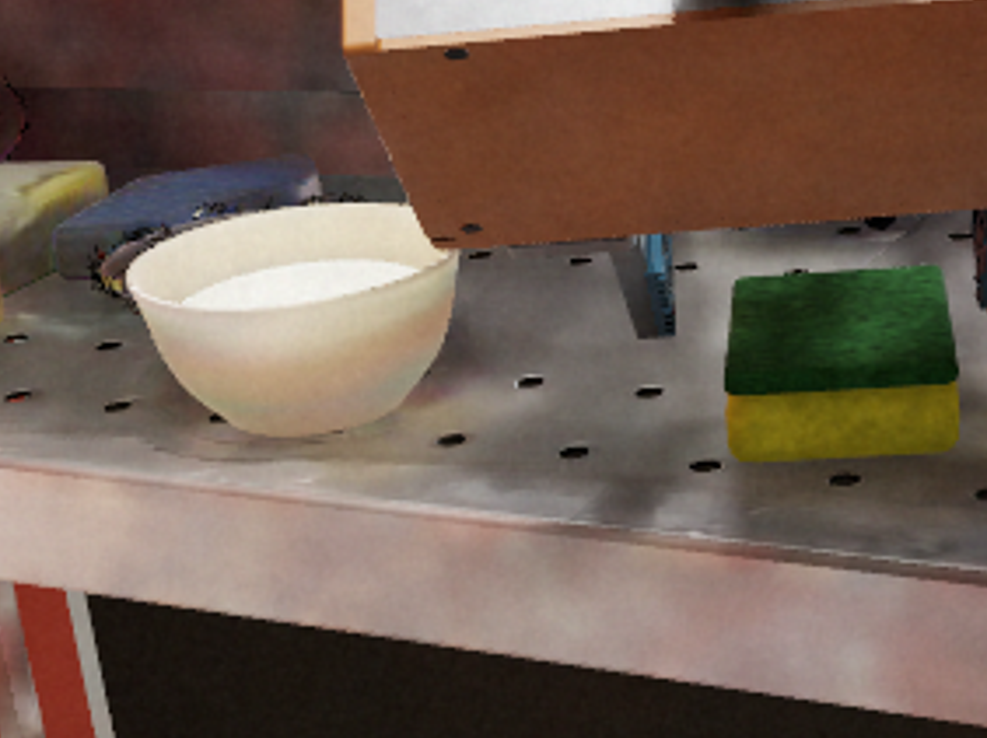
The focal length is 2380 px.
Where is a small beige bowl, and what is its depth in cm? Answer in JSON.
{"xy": [288, 375], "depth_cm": 61.0}
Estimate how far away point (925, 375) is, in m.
0.566
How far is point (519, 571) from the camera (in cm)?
57.4
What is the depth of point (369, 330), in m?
0.608
